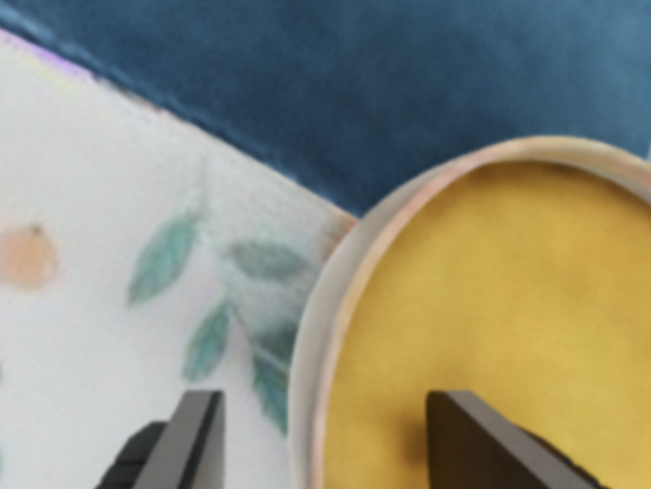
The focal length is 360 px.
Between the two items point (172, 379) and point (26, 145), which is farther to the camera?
point (172, 379)

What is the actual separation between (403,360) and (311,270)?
1.83 inches

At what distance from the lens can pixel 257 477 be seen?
0.388ft

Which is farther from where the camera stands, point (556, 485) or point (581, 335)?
point (581, 335)

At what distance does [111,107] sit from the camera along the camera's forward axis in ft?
0.301

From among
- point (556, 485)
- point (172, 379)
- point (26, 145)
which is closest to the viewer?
point (556, 485)

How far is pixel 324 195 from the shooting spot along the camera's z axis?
0.123 meters

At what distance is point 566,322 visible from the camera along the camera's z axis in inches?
3.85

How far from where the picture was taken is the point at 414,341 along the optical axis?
83 mm

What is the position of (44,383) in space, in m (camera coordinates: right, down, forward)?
(-0.077, 0.036, 0.094)

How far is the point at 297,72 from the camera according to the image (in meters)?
0.116

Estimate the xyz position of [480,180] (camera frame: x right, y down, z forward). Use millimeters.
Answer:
(34, -16, 88)

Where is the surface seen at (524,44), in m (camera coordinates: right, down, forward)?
(0.079, -0.084, 0.152)

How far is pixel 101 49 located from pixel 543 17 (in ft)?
0.572

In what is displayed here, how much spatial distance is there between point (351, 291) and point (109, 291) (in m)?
0.074

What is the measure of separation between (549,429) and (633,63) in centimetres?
16.8

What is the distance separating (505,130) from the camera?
5.89 inches

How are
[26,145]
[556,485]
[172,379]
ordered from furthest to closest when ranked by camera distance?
1. [172,379]
2. [26,145]
3. [556,485]

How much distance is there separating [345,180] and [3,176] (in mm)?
102

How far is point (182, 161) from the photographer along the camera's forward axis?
0.102m

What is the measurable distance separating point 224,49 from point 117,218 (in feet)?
0.209

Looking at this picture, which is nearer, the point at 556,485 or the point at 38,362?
the point at 556,485

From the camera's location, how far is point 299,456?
0.223 ft
